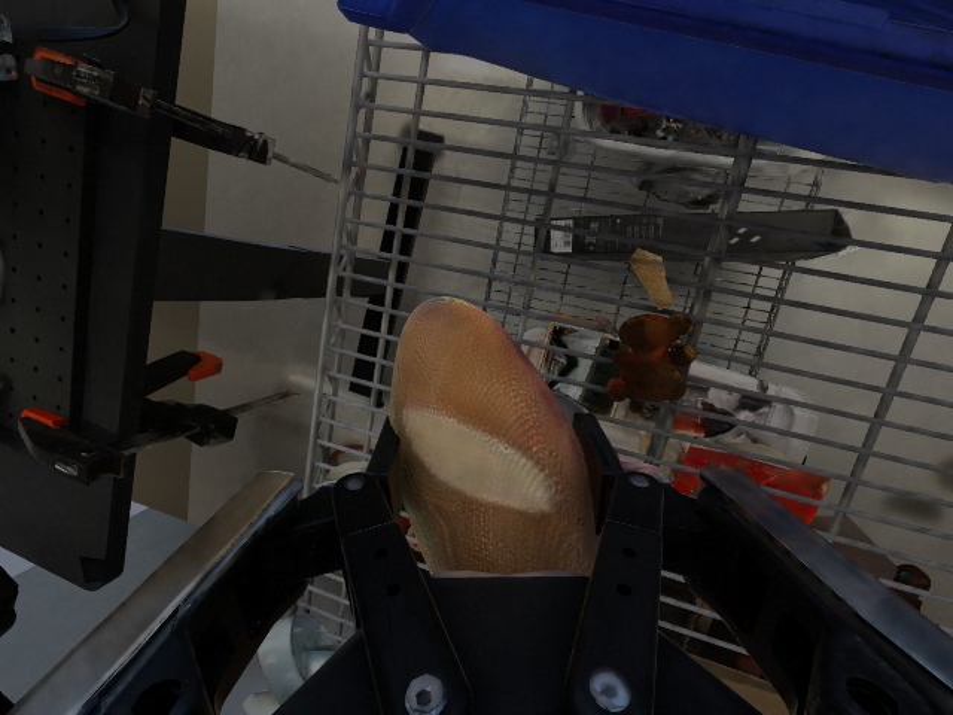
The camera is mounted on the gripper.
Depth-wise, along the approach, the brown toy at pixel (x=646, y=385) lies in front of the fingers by 11 centimetres.
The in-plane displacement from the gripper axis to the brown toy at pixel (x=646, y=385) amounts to 10 centimetres to the right and 3 centimetres down.
